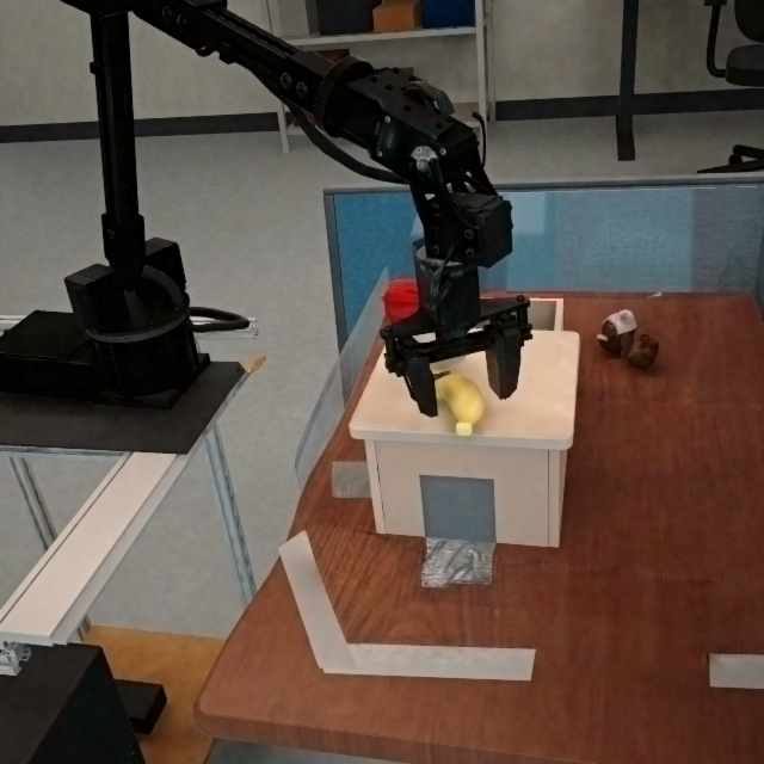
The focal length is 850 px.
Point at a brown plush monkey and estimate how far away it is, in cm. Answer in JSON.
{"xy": [626, 327], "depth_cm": 81.8}
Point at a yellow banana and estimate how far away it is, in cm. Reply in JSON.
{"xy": [466, 411], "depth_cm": 55.4}
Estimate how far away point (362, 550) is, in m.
0.624
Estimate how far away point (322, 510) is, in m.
0.669
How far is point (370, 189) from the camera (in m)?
1.096
